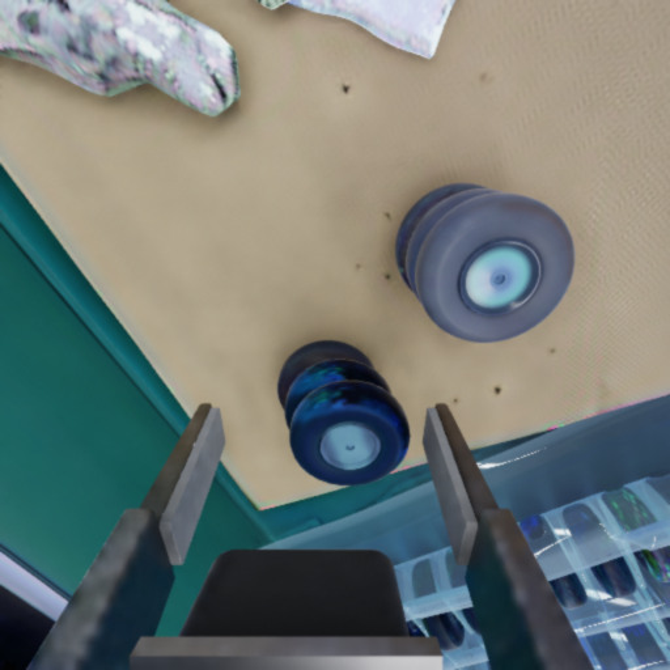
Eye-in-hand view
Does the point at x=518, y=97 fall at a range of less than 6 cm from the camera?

No

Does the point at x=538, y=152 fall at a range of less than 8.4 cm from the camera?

No

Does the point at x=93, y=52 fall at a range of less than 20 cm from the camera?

Yes

